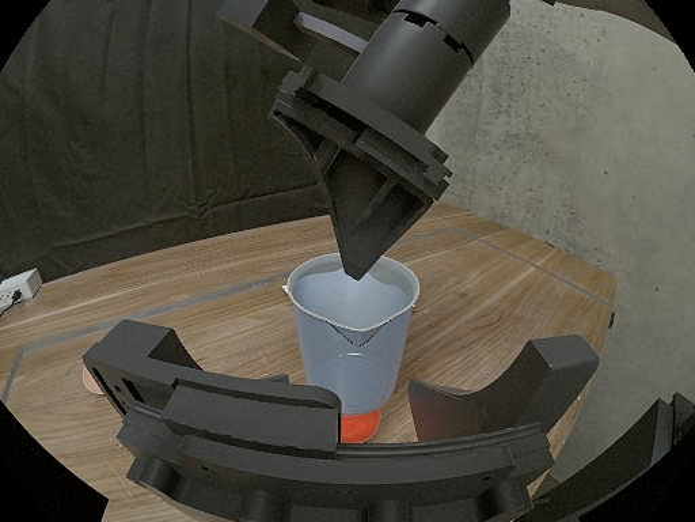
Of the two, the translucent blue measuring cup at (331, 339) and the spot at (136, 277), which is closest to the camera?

the translucent blue measuring cup at (331, 339)

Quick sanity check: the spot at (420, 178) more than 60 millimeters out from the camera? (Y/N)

Y

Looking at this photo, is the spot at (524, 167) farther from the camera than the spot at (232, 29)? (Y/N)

Y

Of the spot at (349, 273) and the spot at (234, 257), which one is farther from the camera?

the spot at (234, 257)

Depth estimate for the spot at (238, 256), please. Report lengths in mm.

532 millimeters

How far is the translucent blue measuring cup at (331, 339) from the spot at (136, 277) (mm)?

513 millimeters

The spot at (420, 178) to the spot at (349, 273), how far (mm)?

86 millimeters

